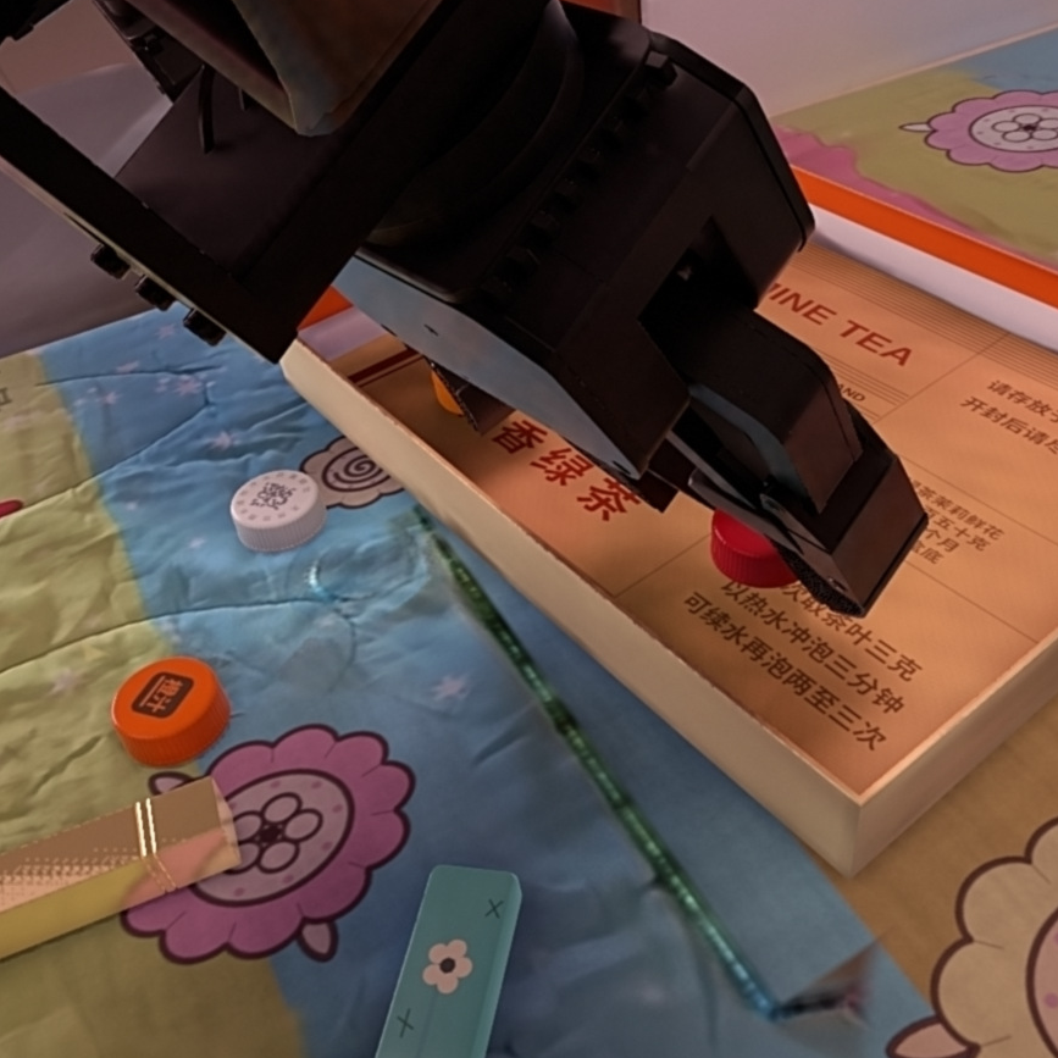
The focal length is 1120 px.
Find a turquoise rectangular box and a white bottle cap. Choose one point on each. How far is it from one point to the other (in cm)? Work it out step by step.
Turquoise rectangular box: at (457, 941), depth: about 26.2 cm
White bottle cap: at (292, 522), depth: about 37.7 cm
Difference across the image: about 12.0 cm
Depth difference = 37.7 - 26.2 = 11.5 cm
Straight-line distance = sqrt(difference across the image^2 + depth difference^2) = sqrt(12.0^2 + 11.5^2) = 16.6 cm
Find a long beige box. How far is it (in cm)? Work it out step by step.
Position in the image: (192, 818)
Edges: (142, 851), (232, 817)
Apparent span = sqrt((232 - 142)^2 + (851 - 817)^2) = 96 px
Real span: about 2.6 cm
Distance from the camera = focal length * real span / apparent span = 1120 * 2.6 / 96 = 30.3 cm
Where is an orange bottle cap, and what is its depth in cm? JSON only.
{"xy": [181, 719], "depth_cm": 31.5}
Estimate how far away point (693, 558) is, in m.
0.362
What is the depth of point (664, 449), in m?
0.288
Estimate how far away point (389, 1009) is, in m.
0.253
